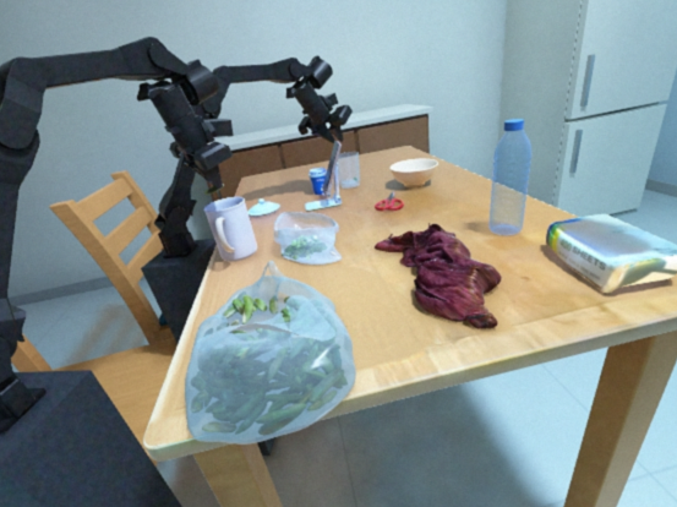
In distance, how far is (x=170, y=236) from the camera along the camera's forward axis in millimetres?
809

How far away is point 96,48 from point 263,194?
151.2cm

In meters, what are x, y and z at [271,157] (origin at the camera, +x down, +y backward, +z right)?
(-0.529, -1.839, -0.371)

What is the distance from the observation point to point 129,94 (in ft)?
6.35

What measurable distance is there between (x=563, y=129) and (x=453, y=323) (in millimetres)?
1948

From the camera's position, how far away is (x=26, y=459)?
16.31 inches

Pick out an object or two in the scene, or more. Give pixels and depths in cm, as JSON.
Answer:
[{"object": "maroon towel", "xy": [458, 277], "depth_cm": 49.7}, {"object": "china mug", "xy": [235, 240], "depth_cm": 73.4}, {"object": "clear water bottle", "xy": [501, 218], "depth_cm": 66.1}]

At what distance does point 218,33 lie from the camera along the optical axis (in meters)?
1.89

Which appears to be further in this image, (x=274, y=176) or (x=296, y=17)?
(x=296, y=17)

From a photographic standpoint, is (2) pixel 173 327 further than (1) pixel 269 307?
Yes

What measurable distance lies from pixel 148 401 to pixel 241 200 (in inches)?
21.67

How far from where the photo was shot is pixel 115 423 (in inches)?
21.46

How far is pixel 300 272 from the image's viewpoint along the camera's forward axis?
26.44 inches

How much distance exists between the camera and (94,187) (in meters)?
2.12

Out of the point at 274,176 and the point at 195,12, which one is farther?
the point at 195,12

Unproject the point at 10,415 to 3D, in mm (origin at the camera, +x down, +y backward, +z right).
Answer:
(210, -434, -425)

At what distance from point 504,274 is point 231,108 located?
200.4 centimetres

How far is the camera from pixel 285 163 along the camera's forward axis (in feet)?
6.13
